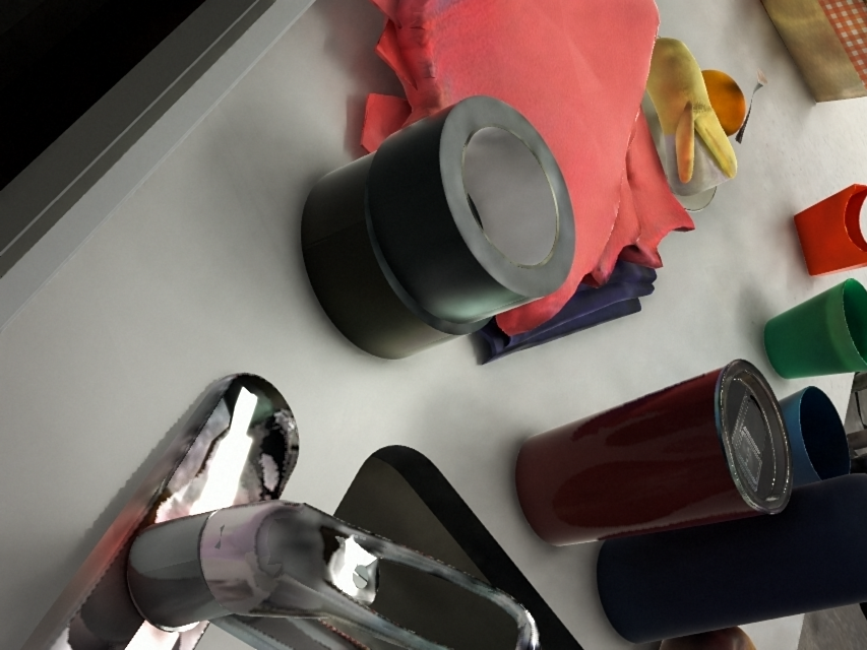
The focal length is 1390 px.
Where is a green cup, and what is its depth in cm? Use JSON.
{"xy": [830, 332], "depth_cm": 112.3}
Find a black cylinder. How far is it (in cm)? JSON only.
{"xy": [521, 250], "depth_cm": 77.2}
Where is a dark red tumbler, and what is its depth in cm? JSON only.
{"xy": [603, 486], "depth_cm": 79.7}
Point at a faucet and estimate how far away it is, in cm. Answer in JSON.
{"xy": [277, 573], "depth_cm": 53.8}
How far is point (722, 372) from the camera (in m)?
0.774
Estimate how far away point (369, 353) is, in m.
0.767
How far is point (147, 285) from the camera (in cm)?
65.5
